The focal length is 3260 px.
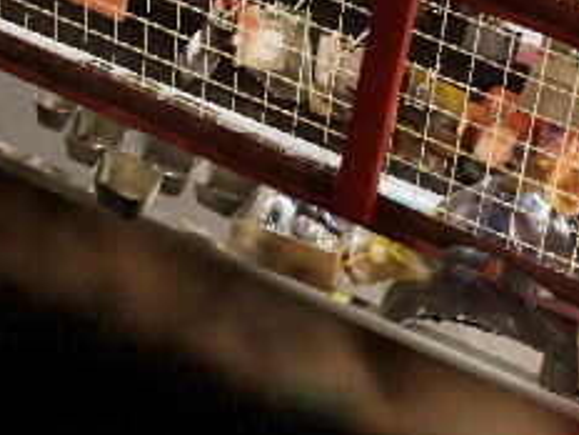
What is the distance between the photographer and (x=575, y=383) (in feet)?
13.773

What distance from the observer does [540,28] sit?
157.06 inches

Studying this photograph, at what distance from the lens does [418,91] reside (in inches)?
163.10

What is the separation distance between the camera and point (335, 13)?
522.4cm

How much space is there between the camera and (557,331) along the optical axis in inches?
164.02

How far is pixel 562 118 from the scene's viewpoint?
4066 mm

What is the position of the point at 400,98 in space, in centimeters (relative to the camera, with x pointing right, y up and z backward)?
(14.3, 15.3, -419.9)

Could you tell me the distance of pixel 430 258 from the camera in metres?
4.226

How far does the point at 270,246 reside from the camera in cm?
431.8

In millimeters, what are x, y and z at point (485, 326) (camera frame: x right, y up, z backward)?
(253, -140, -4215)

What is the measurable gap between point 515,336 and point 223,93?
131.1cm
